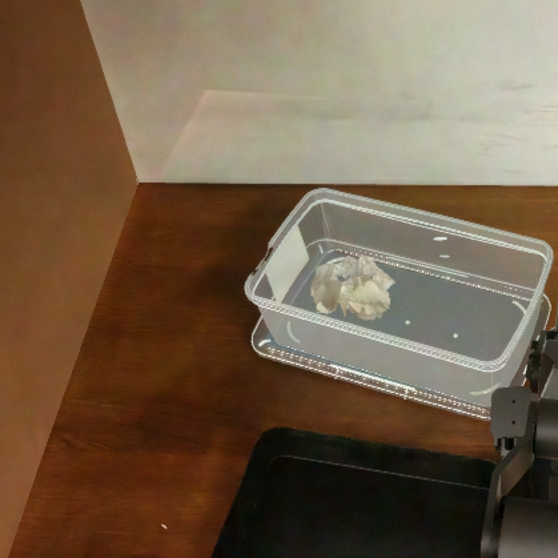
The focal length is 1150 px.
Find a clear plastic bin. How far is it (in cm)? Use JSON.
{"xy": [458, 275], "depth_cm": 138.9}
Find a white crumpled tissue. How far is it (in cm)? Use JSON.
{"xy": [350, 292], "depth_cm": 134.7}
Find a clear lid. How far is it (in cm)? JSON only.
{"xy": [390, 386], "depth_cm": 130.2}
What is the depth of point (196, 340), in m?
1.37
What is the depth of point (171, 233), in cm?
150.2
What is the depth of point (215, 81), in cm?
143.9
